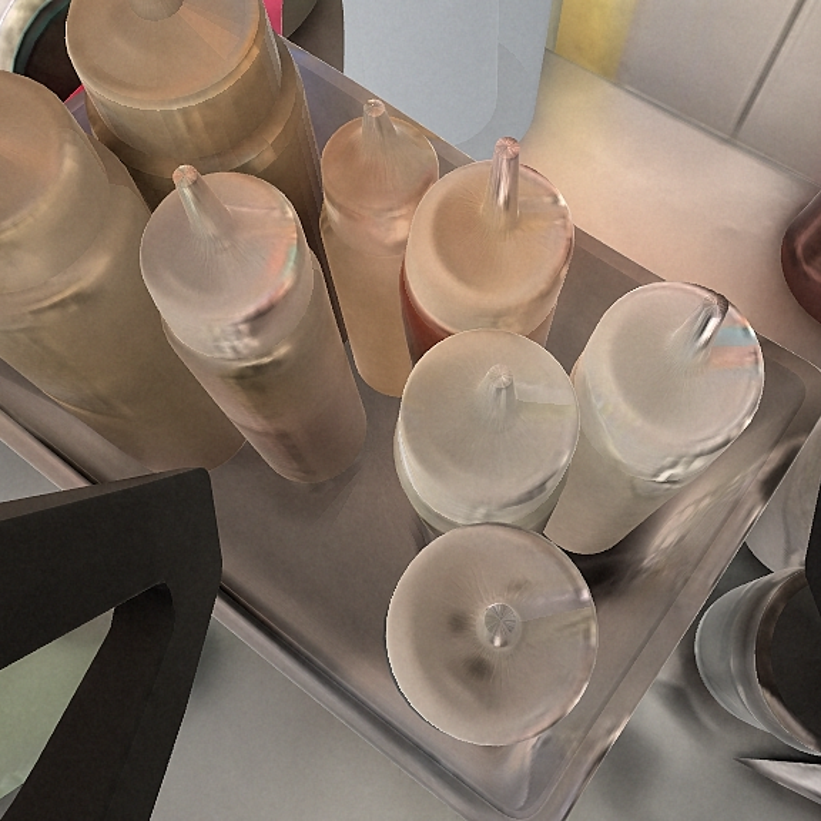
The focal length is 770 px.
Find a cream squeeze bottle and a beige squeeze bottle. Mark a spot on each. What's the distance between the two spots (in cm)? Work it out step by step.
Cream squeeze bottle: at (689, 396), depth ≈ 18.9 cm
Beige squeeze bottle: at (240, 250), depth ≈ 19.8 cm
Gap across the image ≈ 12.0 cm
Depth gap = 19.8 - 18.9 = 0.9 cm
Total distance = sqrt(gap across the image^2 + depth gap^2) = sqrt(12.0^2 + 0.9^2) = 12.0 cm
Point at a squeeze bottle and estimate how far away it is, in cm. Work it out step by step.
Location: (496, 667)
Opposite edges: (414, 557), (569, 712)
Size in pixels = sqrt((569 - 414)^2 + (712 - 557)^2) = 219 px
True size ≈ 4.8 cm
Depth = focal length * true size / size in pixels = 770 * 4.8 / 219 = 16.9 cm
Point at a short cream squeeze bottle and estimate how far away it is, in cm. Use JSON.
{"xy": [466, 395], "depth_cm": 18.6}
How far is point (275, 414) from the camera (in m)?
0.253
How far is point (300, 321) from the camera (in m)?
0.220
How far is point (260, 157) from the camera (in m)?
0.226
